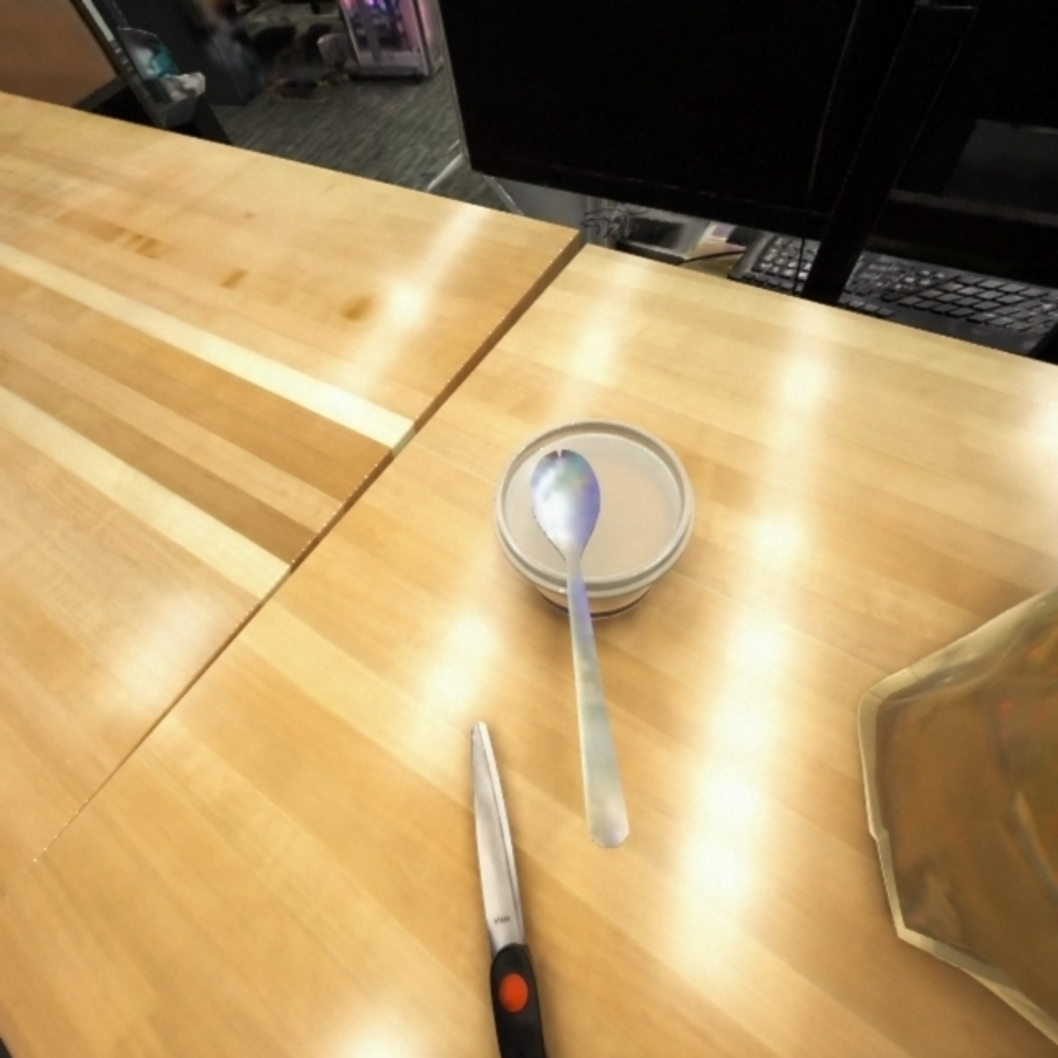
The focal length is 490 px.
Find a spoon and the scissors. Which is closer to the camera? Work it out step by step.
Spoon: pixel (567, 529), depth ≈ 21.8 cm
Scissors: pixel (506, 954), depth ≈ 19.1 cm
Compare the depths: 19.1 < 21.8
Closer: scissors
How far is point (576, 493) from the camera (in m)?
0.226
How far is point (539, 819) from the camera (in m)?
0.225
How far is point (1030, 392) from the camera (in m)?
0.305
